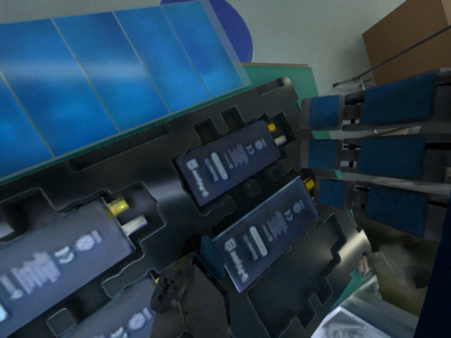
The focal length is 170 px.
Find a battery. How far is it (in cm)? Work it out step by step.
Location: (263, 234)
Edges: (255, 207), (286, 249)
Span in the image = √((286 − 255)² + (249 − 207)²) = 52 px
Real span ≈ 4.4 cm
Distance = focal length × real span ÷ span in the image = 170 × 4.4 ÷ 52 = 14.4 cm
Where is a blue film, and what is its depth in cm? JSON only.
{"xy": [53, 97], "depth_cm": 12.4}
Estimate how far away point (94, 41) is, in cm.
13.9
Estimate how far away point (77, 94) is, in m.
0.130
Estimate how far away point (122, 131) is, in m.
0.138
